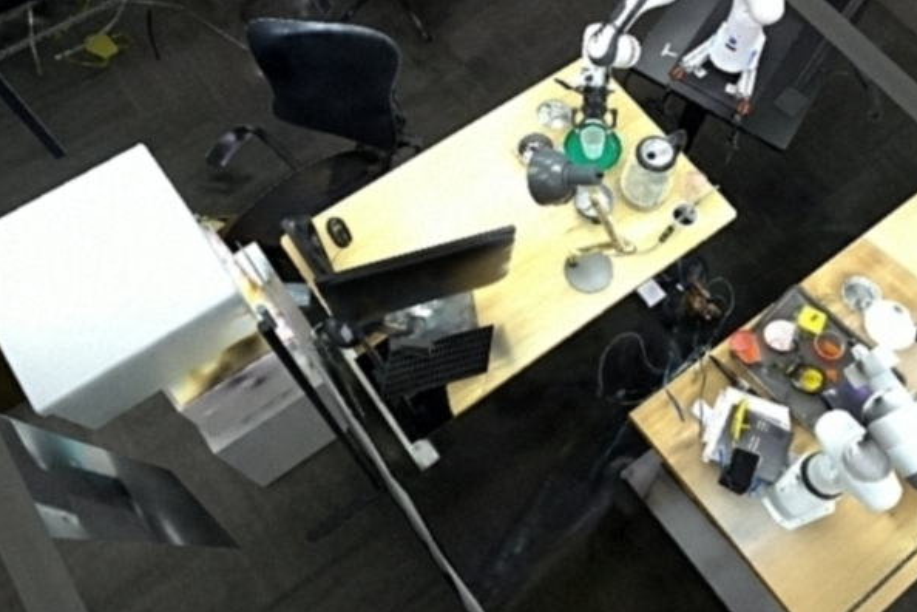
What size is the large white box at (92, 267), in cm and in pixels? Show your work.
Physical span ~ 53.2 cm
Opposite edges: (51, 191), (160, 389)
Span in pixels = sqrt((160 - 51)**2 + (389 - 191)**2) = 226 px
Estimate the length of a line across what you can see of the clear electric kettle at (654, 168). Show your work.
Physical span ~ 14.0 cm
Opposite edges: (628, 160), (674, 175)
Span in pixels = sqrt((674 - 628)**2 + (175 - 160)**2) = 48 px
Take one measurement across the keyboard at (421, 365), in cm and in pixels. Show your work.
Physical span ~ 31.6 cm
Opposite edges: (384, 376), (490, 347)
Span in pixels = sqrt((490 - 384)**2 + (376 - 347)**2) = 110 px
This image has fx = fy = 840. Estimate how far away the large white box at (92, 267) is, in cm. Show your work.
Distance from the camera = focal length * physical span / span in pixels = 840 * 53.2 / 226 = 197.7 cm
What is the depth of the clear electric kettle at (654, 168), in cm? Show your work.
Distance from the camera = focal length * physical span / span in pixels = 840 * 14.0 / 48 = 245.0 cm
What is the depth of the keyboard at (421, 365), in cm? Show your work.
Distance from the camera = focal length * physical span / span in pixels = 840 * 31.6 / 110 = 241.3 cm
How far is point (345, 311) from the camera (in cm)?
218.1
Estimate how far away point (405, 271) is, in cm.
203.6
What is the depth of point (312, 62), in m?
2.70
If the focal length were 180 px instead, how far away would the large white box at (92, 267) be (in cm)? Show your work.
Distance from the camera = focal length * physical span / span in pixels = 180 * 53.2 / 226 = 42.4 cm
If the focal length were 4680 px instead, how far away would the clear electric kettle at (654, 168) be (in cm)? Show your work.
Distance from the camera = focal length * physical span / span in pixels = 4680 * 14.0 / 48 = 1365.0 cm
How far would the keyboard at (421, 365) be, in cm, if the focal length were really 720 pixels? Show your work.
Distance from the camera = focal length * physical span / span in pixels = 720 * 31.6 / 110 = 206.8 cm
